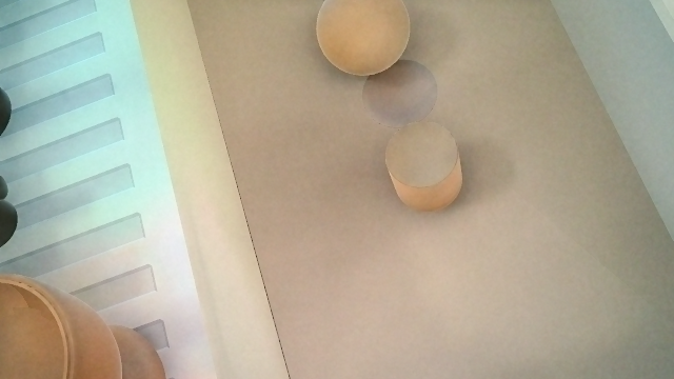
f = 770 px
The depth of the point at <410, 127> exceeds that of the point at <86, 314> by 11.9 cm.
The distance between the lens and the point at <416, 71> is 34.7 cm.
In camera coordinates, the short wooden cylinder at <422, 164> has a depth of 29.9 cm.
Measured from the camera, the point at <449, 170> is 29.7 cm away.
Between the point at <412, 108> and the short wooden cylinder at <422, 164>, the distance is 5.0 cm.
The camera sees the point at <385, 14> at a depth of 31.9 cm.
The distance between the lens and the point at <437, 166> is 29.8 cm.
